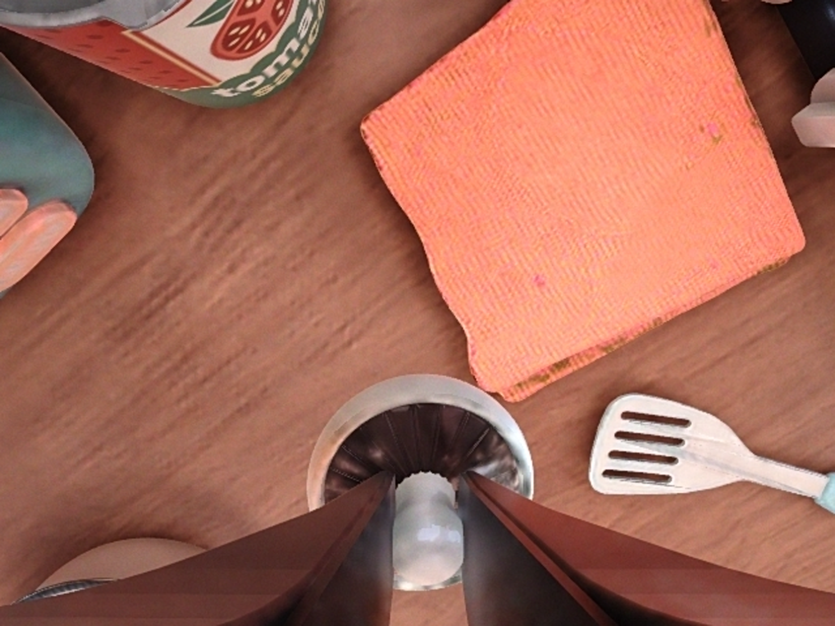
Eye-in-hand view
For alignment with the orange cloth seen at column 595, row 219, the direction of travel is right.
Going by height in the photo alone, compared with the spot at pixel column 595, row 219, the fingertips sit lower.
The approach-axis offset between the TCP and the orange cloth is 8.4 centimetres.
